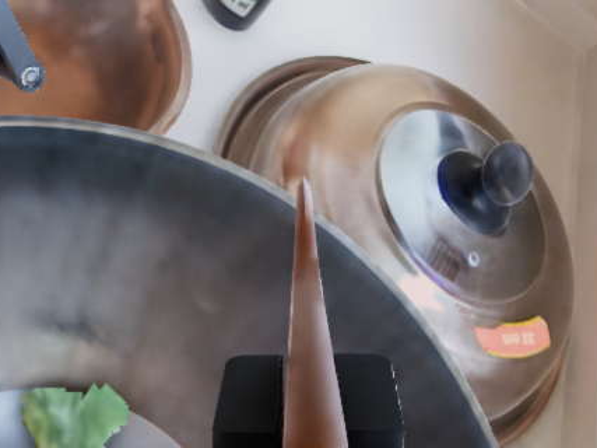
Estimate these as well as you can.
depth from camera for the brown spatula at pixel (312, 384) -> about 8.9 cm
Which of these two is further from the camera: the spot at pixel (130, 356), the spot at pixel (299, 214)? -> the spot at pixel (130, 356)
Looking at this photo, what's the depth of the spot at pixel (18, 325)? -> about 35.4 cm
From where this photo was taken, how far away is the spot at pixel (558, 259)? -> about 62.3 cm
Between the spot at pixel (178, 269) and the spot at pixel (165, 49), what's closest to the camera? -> the spot at pixel (178, 269)
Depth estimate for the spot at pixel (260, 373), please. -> about 10.5 cm
